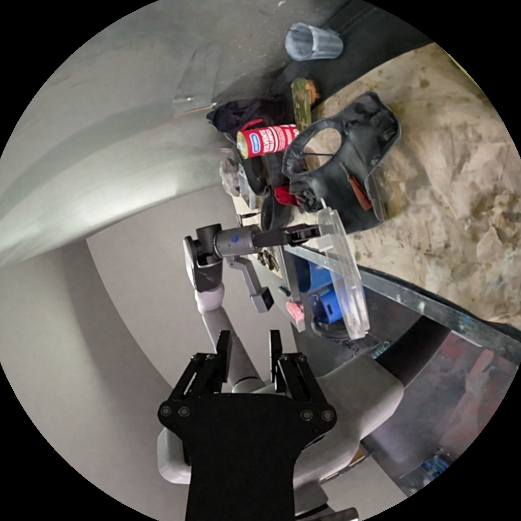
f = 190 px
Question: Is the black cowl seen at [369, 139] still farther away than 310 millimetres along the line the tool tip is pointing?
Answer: nope

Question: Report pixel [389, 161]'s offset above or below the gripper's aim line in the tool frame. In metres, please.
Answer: The gripper should go 0.170 metres up.

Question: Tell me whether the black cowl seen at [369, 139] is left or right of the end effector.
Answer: Right!

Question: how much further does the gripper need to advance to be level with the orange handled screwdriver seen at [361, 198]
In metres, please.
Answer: Still 0.300 metres.

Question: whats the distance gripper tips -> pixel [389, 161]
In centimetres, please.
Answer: The fingertips are 38.8 centimetres from pixel [389, 161].

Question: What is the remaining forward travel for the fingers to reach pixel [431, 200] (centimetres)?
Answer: It's 15.1 centimetres.

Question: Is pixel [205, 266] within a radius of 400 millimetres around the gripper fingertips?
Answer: yep

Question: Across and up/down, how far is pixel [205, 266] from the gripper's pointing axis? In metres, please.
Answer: Move the gripper 0.108 metres left and 0.064 metres down.

